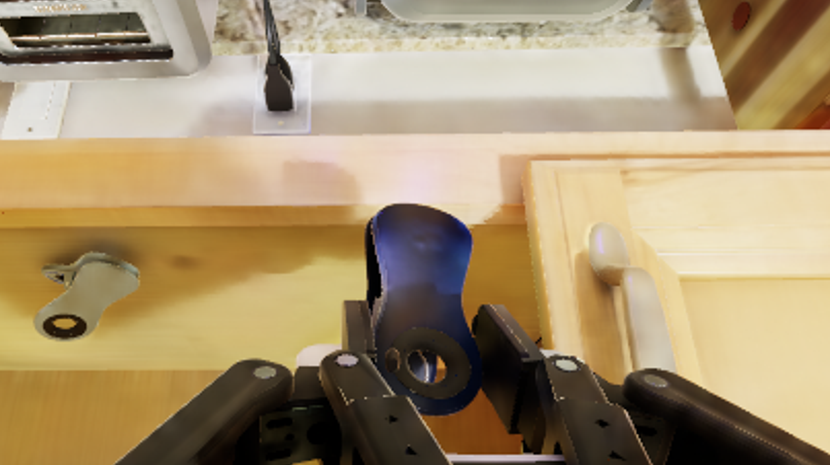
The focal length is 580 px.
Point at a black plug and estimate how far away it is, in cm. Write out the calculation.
Location: (277, 85)
Endpoints: (279, 65), (279, 110)
Span in the image = 110 - 65 = 45 px
Actual span ≈ 5.3 cm
Distance from the camera = focal length * actual span / span in the image = 580 * 5.3 / 45 = 68.3 cm
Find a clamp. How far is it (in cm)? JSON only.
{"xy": [85, 284], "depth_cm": 32.0}
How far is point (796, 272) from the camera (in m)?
0.241
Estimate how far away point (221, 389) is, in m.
0.112
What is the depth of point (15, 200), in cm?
28.5
